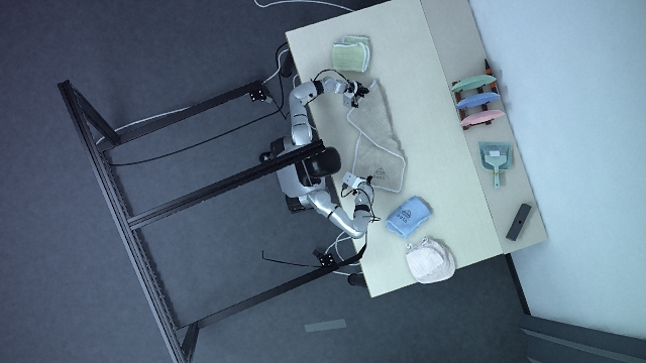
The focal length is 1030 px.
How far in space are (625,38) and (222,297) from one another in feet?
8.580

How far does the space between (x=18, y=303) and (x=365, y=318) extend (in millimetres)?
1709

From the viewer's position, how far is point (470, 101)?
429.5cm

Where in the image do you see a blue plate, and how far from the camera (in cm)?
(469,103), 446.3 cm

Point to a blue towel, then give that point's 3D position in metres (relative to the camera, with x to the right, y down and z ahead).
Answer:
(398,219), at (0.322, 0.162, 4.395)

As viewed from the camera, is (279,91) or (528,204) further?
(279,91)

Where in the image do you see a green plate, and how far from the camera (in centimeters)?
[477,80], 429.1 centimeters

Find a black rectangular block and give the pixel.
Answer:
[516, 229]

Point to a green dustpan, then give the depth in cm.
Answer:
[502,150], 447.3 cm

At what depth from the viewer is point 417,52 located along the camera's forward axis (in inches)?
176.51

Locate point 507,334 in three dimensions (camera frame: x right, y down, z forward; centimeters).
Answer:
(93.9, 78.0, 523.6)

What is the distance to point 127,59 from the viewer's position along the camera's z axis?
512.8 cm

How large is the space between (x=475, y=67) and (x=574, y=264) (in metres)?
0.957

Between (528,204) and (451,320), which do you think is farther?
(451,320)

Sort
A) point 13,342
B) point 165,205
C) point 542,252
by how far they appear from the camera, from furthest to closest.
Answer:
point 13,342 > point 542,252 > point 165,205

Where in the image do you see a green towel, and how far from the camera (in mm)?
[350, 47], 4407 mm

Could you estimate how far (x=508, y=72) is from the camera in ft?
14.206

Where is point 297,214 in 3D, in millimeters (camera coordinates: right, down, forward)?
(-129, 165, 5166)

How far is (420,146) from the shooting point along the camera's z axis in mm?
4458

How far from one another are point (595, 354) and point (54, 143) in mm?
2738

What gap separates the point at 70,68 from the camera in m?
5.097

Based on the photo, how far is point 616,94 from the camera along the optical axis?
11.012ft

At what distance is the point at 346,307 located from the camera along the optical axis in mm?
5161
